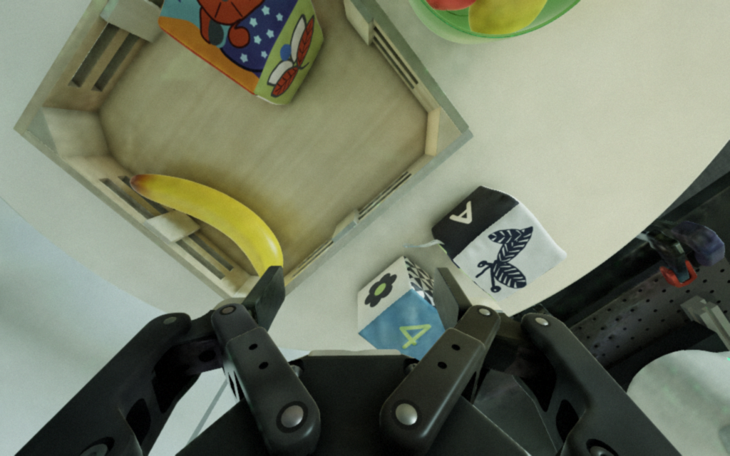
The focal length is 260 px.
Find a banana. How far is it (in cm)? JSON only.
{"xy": [218, 216], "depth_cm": 26.6}
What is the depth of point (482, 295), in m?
0.338
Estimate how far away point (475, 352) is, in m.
0.077
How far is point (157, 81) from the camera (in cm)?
26.0
